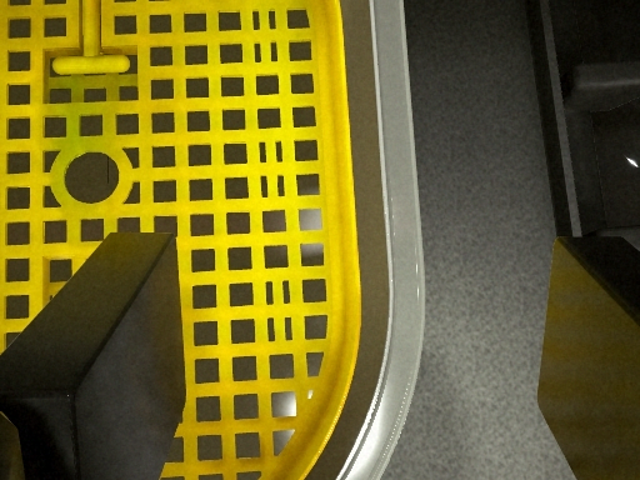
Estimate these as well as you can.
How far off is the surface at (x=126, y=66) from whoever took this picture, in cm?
Somewhere near 23.9 centimeters.

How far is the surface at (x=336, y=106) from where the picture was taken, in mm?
233 millimeters, roughly.

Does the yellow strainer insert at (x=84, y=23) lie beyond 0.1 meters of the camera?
Yes

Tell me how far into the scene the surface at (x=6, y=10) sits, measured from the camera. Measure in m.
0.240 meters from the camera.

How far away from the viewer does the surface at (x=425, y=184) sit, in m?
Around 0.256 meters.

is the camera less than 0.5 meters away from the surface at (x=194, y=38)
Yes

